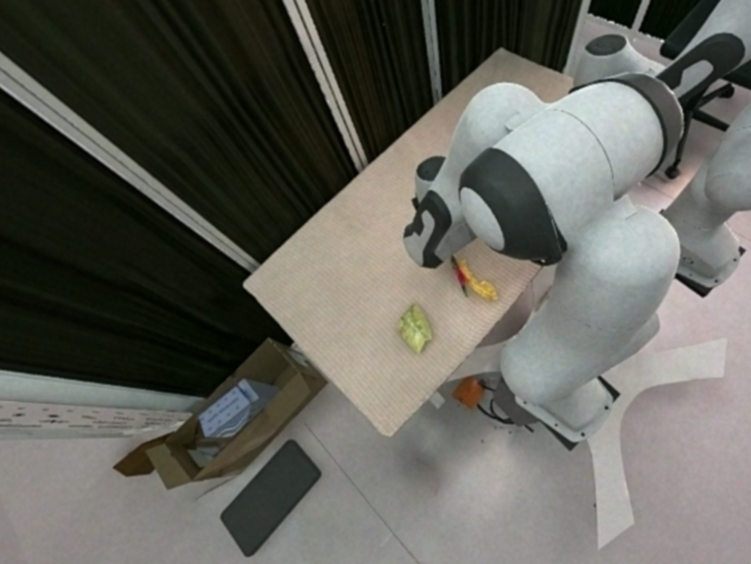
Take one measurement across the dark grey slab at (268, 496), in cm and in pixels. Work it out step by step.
True size ≈ 19.6 cm
Edges: (251, 481), (288, 514)
Size in pixels = √((288 − 251)² + (514 − 481)²) = 50 px
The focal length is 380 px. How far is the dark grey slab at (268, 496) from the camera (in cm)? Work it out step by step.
Distance from the camera = focal length × true size ÷ size in pixels = 380 × 19.6 ÷ 50 = 149.0 cm
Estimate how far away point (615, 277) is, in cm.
32.8
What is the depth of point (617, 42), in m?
0.696
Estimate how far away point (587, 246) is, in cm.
33.7
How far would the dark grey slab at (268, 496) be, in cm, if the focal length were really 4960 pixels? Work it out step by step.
Distance from the camera = focal length × true size ÷ size in pixels = 4960 × 19.6 ÷ 50 = 1944.3 cm
